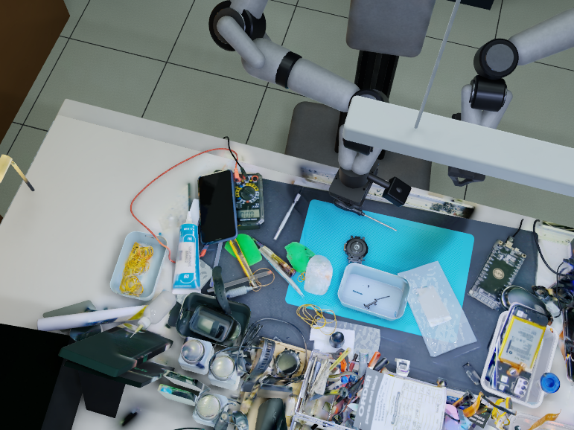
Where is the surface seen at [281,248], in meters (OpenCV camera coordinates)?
(-0.011, 0.070, 1.401)

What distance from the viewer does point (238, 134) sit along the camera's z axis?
2.404 metres

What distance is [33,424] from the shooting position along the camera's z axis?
1.110m

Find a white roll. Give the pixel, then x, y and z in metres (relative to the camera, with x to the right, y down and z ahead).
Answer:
[73, 319], at (-0.403, 0.197, 1.293)

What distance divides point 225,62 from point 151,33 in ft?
1.042

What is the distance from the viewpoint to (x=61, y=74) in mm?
2505

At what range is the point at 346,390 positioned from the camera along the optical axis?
1183mm

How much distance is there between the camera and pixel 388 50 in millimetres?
1477

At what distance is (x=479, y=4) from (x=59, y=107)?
1.648 metres

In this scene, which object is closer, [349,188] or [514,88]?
[349,188]

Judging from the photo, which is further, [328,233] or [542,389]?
[328,233]

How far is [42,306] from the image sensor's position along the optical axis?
53.22 inches

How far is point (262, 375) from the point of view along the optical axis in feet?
4.195

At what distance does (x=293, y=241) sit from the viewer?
4.620ft

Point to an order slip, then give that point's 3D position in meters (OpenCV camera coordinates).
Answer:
[398,414], at (0.199, 0.354, 1.208)

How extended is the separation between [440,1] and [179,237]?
1.773 meters

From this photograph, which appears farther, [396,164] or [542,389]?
[396,164]

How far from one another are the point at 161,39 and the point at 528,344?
1.841 m

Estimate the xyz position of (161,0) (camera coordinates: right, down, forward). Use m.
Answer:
(-0.490, -0.842, 2.653)
